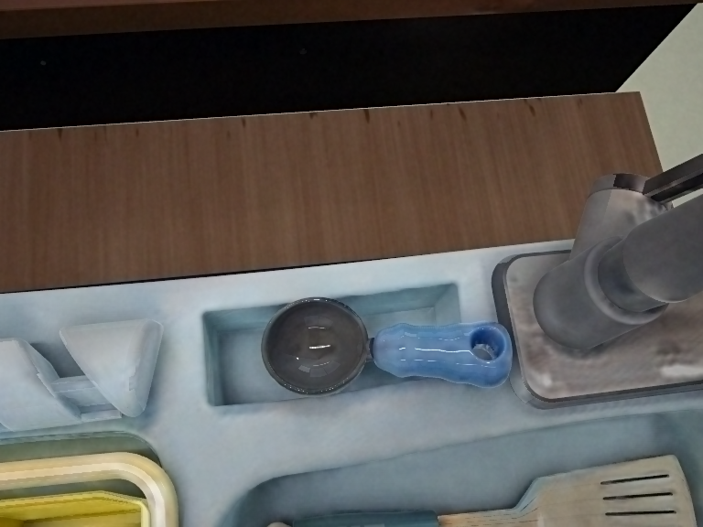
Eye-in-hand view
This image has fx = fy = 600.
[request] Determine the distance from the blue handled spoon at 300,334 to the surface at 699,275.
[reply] 0.133 m
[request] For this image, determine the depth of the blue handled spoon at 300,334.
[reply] 0.226 m
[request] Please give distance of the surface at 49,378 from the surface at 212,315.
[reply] 0.057 m
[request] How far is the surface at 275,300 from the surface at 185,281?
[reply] 0.033 m
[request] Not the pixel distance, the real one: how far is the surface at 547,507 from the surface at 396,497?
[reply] 0.064 m
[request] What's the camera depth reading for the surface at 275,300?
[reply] 0.218 m
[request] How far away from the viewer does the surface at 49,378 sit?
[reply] 0.193 m
